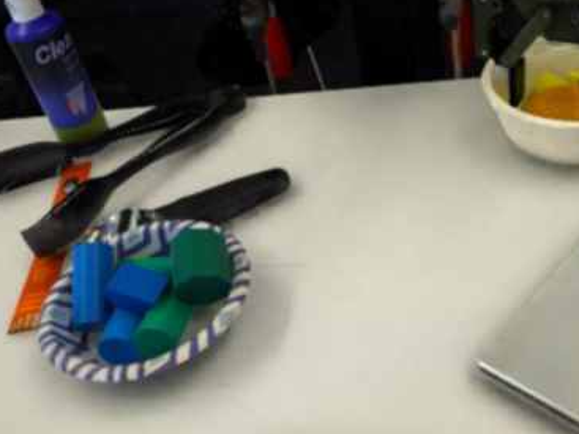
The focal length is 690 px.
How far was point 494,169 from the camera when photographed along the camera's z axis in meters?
0.569

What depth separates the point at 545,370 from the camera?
39.3 cm

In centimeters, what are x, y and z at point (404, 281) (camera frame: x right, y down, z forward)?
(8.4, 4.7, 49.6)

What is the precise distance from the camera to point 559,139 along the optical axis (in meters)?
0.519

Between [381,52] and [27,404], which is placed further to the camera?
[381,52]

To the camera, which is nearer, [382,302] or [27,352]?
[382,302]

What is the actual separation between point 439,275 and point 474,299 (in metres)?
0.034

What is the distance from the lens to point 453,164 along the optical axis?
1.919ft

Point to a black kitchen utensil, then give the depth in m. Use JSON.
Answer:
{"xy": [196, 120], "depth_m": 0.675}

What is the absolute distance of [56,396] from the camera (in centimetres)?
48.7

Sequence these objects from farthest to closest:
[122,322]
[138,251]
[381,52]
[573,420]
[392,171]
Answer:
[381,52] > [392,171] > [138,251] > [122,322] > [573,420]

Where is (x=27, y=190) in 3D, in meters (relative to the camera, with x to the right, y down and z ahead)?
(-0.253, -0.026, 0.693)

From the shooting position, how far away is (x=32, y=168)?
2.293ft

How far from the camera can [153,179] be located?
0.663m

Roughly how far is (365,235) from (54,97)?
1.099 ft

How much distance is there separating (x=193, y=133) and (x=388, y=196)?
0.211 metres

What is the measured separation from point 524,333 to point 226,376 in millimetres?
196

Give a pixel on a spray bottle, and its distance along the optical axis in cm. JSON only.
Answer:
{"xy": [76, 95], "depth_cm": 67.7}

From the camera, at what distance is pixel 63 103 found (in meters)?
0.675
